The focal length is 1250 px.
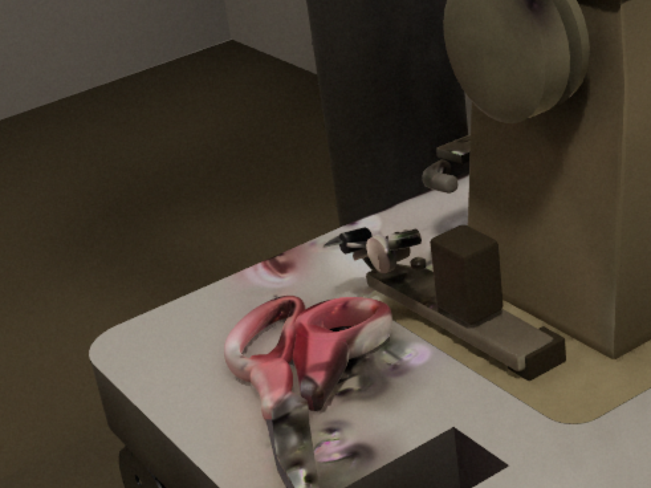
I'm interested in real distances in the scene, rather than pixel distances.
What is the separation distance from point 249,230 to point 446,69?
1.201 meters

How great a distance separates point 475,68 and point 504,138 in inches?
2.99

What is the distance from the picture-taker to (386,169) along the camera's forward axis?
1.333 m

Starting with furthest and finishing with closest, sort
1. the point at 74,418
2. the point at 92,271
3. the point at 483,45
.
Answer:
1. the point at 92,271
2. the point at 74,418
3. the point at 483,45

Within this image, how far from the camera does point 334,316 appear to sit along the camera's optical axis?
27.77 inches

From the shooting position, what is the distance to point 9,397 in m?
2.058

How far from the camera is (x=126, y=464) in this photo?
1601 mm

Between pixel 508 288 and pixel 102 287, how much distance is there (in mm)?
1720

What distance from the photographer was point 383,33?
4.131ft

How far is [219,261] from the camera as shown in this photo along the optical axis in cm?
236.7

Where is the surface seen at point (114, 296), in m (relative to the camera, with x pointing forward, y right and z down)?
(2.306, -0.388, 0.096)

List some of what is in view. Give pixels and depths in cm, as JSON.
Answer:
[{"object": "beige sewing machine hand wheel", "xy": [523, 9], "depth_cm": 56.6}, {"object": "pink snips", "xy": [298, 474], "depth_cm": 58.8}]

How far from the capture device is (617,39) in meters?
0.585

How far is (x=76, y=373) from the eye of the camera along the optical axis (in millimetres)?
2095

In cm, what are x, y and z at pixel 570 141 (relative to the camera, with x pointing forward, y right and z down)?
(62.9, 12.3, -5.1)

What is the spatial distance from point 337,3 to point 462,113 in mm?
193

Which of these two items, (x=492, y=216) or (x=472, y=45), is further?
(x=492, y=216)
